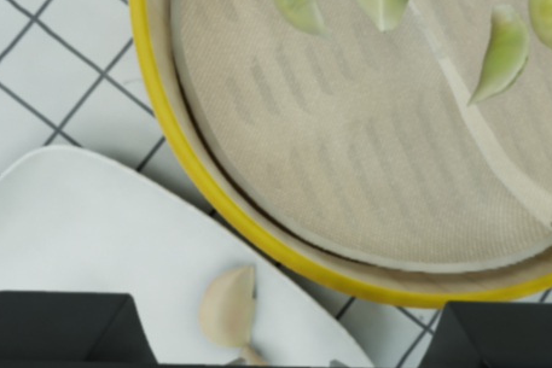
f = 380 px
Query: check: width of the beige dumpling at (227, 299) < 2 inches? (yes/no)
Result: yes
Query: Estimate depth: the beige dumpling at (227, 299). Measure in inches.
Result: 7.6
